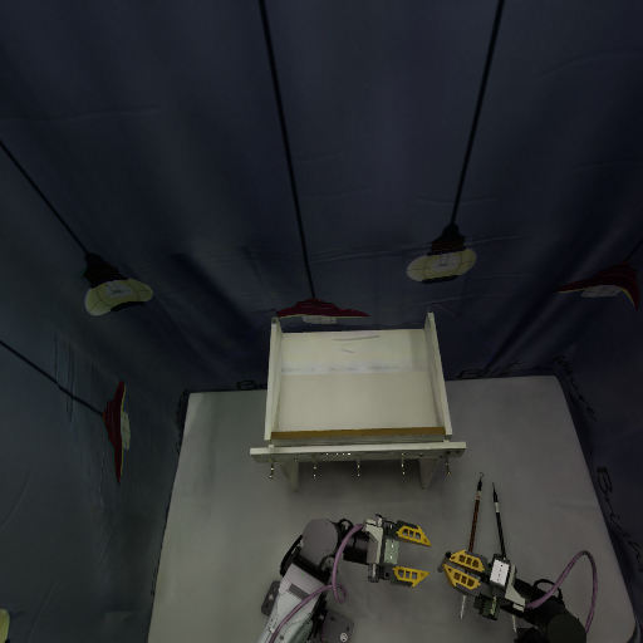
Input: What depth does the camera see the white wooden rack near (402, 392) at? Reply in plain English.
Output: Looks like 94.5cm.
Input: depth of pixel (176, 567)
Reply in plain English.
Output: It's 111.7cm away.
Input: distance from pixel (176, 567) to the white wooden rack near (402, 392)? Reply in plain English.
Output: Just about 68.6cm.
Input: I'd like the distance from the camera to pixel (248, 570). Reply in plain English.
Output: 110.0cm.
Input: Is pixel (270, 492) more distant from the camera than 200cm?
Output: No.
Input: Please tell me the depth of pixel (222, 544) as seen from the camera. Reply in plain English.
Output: 113.4cm or so.
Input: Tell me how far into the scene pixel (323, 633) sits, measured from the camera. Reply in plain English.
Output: Its depth is about 100.1cm.
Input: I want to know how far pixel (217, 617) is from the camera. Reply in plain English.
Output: Roughly 105.7cm from the viewpoint.
